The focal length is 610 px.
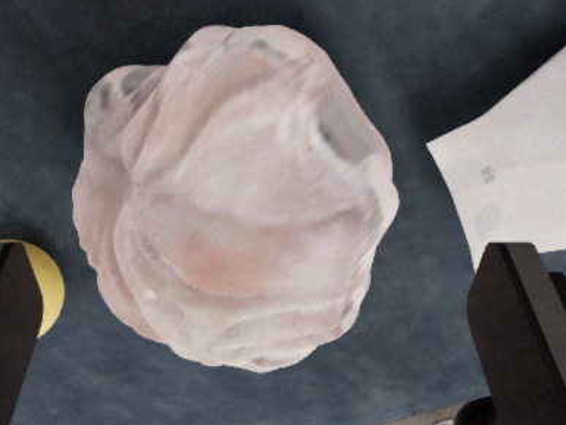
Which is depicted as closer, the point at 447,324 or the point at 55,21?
the point at 55,21

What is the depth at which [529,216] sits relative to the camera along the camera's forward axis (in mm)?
222

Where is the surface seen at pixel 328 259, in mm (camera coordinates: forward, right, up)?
(176, 13, -14)

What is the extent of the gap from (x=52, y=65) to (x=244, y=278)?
124 mm

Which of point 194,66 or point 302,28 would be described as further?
point 302,28

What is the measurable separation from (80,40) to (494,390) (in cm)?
18.7

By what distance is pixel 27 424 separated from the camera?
0.41m

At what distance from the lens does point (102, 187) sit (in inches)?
7.46

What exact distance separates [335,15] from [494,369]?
15.0 cm

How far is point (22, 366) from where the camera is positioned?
4.32 inches

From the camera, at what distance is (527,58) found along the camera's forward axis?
0.23 m

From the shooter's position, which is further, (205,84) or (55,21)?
(55,21)

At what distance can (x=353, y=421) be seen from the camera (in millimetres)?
419

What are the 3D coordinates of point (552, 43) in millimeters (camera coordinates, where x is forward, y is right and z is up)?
(231, 100, 63)

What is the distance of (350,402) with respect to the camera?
0.40 meters

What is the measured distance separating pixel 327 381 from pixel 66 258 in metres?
0.18

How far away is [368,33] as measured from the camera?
8.89 inches

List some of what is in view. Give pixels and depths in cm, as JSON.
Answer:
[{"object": "white ruffled ball", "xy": [246, 137], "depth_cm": 16.7}]
